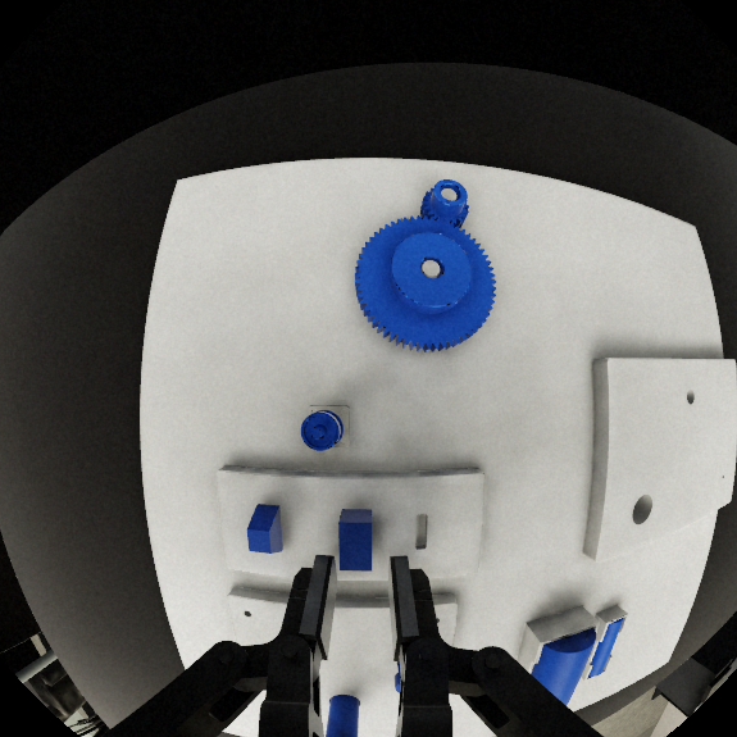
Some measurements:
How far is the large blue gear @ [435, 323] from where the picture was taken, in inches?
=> Looks like 5.2 inches.
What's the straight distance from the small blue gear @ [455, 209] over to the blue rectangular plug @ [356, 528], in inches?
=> ~5.4 inches
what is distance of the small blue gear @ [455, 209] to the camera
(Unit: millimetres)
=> Its depth is about 131 millimetres.
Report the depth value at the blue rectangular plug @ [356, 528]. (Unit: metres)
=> 0.110 metres from the camera.
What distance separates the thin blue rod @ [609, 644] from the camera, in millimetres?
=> 108 millimetres.
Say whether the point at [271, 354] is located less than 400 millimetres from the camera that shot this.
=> yep
